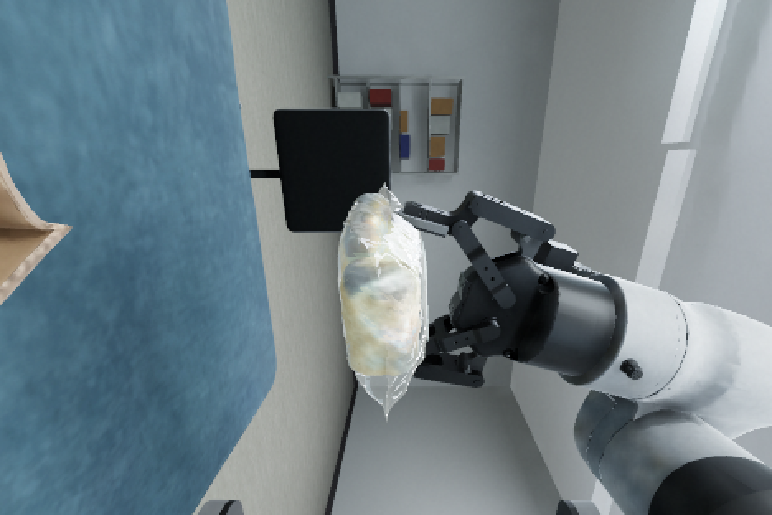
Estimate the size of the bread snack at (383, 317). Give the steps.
True span ≈ 15.1 cm
Opposite edges: (380, 189), (386, 420)
Apparent span = √((386 - 380)² + (420 - 189)²) = 231 px
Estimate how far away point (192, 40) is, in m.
0.463
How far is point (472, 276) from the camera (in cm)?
24.3
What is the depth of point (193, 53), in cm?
46.7
